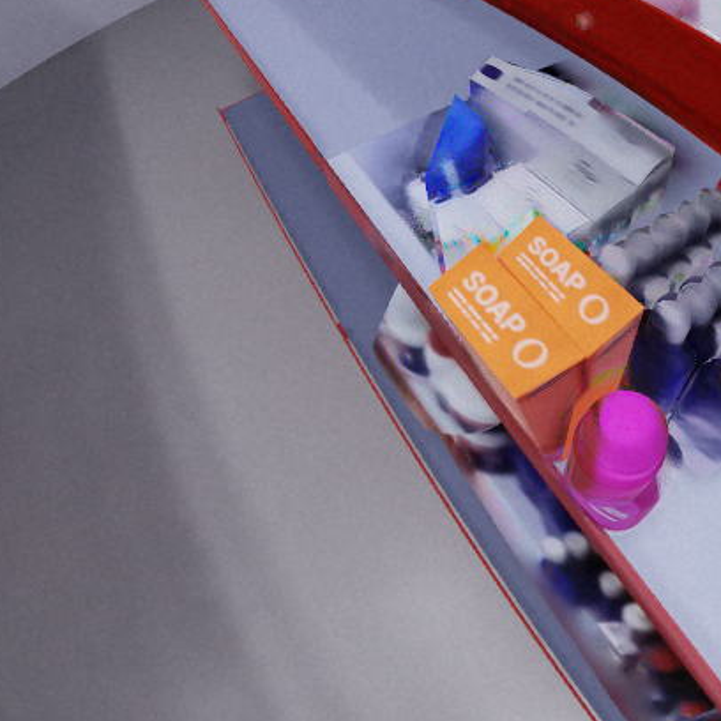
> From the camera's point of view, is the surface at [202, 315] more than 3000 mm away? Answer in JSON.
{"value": false}
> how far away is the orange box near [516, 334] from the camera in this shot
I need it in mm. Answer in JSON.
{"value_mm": 333}
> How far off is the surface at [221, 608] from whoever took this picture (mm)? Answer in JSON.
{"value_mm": 875}
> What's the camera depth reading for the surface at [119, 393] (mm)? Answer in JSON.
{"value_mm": 1142}
